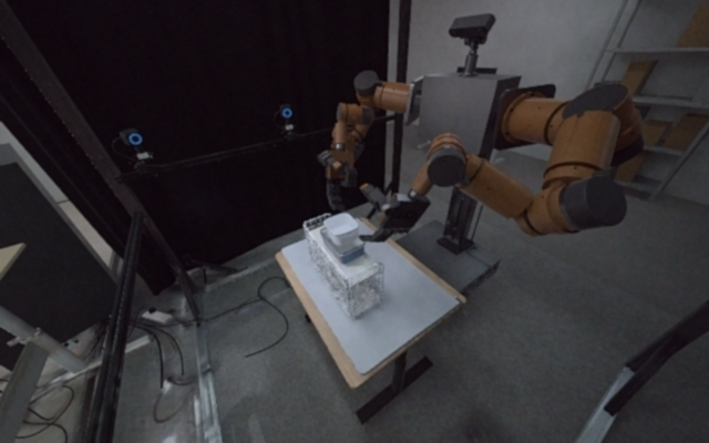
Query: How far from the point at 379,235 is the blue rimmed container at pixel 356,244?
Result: Approx. 18.6 cm.
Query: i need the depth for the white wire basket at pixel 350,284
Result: Approx. 87.3 cm.
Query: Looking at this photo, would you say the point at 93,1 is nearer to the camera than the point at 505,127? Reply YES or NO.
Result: NO.
